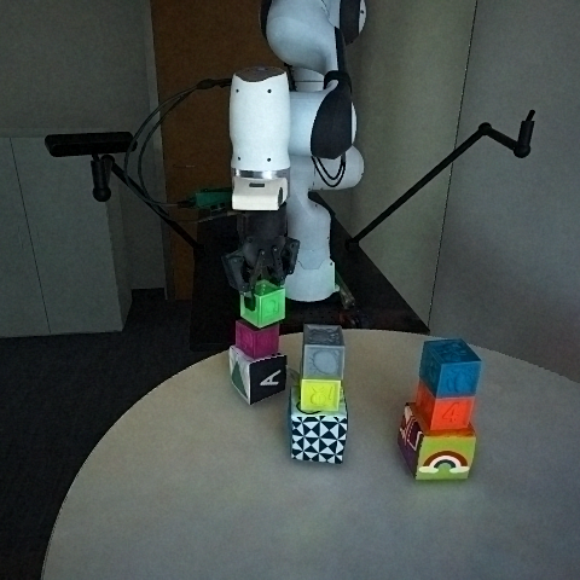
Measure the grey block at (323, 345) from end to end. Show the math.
Real span ≈ 7.5 cm
Opposite edges: (323, 325), (323, 379)
Span in pixels = 379 − 325 = 54 px
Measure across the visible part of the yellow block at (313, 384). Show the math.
Real span ≈ 5.6 cm
Opposite edges: (299, 384), (340, 384)
Span in pixels = 340 − 299 = 41 px
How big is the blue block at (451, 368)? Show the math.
Real span ≈ 8.3 cm
Opposite edges: (419, 370), (480, 367)
Span in pixels = √((480 − 419)² + (370 − 367)²) = 61 px
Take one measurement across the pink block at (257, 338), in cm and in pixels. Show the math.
Real span ≈ 7.4 cm
Opposite edges: (235, 338), (279, 338)
Span in pixels = 279 − 235 = 44 px
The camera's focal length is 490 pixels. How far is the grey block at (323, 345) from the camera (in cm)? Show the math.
Depth = focal length × real span / span in pixels = 490 × 7.5 / 54 = 68.1 cm
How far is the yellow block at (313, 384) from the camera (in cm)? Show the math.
Depth = focal length × real span / span in pixels = 490 × 5.6 / 41 = 66.9 cm
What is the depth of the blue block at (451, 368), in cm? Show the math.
Depth = focal length × real span / span in pixels = 490 × 8.3 / 61 = 66.7 cm
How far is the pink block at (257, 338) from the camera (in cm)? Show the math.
Depth = focal length × real span / span in pixels = 490 × 7.4 / 44 = 82.4 cm
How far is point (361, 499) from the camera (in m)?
0.645
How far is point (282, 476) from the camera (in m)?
0.680
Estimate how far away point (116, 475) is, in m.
0.680
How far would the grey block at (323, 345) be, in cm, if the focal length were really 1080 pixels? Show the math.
Depth = focal length × real span / span in pixels = 1080 × 7.5 / 54 = 150.0 cm
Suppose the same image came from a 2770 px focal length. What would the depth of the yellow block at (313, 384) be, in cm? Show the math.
Depth = focal length × real span / span in pixels = 2770 × 5.6 / 41 = 378.3 cm
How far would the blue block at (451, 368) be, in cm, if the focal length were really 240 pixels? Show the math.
Depth = focal length × real span / span in pixels = 240 × 8.3 / 61 = 32.7 cm
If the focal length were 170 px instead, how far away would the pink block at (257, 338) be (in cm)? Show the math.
Depth = focal length × real span / span in pixels = 170 × 7.4 / 44 = 28.6 cm
